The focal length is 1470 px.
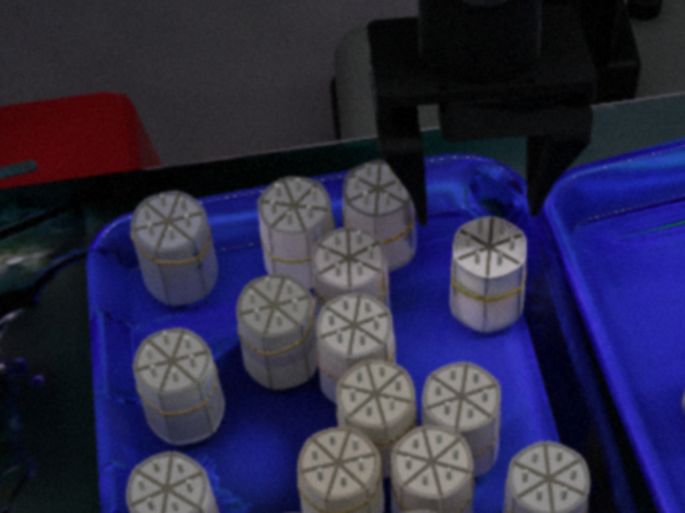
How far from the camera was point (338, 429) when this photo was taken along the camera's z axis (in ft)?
2.327

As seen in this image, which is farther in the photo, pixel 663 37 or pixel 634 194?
pixel 663 37

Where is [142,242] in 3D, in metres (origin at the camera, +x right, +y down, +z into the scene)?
(-0.106, -0.007, 0.780)

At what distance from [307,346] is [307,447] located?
0.241 feet

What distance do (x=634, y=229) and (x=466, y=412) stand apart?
19.2 centimetres

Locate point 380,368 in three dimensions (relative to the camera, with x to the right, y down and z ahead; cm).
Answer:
(1.9, 5.5, 72.0)

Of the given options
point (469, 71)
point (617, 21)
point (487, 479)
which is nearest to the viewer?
point (469, 71)

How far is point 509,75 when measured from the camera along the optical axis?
670mm

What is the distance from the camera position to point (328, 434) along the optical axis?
709 millimetres

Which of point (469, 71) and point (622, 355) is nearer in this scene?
point (469, 71)

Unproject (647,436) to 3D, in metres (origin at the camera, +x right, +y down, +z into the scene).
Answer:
(0.154, 0.091, 0.735)

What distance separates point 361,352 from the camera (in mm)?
734

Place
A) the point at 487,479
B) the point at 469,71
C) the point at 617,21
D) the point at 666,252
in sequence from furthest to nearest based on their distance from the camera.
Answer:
the point at 617,21, the point at 666,252, the point at 487,479, the point at 469,71

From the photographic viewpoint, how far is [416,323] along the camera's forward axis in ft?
2.661

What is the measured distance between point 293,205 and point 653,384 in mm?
216

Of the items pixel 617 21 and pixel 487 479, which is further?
pixel 617 21

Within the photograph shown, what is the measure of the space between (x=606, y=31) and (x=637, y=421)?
2.636 ft

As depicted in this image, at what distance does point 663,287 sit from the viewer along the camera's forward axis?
0.815m

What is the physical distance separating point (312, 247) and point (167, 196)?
8.4cm

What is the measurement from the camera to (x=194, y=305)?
2.710 feet

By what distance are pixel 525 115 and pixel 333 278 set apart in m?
0.143

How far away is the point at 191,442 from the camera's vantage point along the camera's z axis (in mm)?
766

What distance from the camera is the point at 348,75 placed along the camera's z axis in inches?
65.13
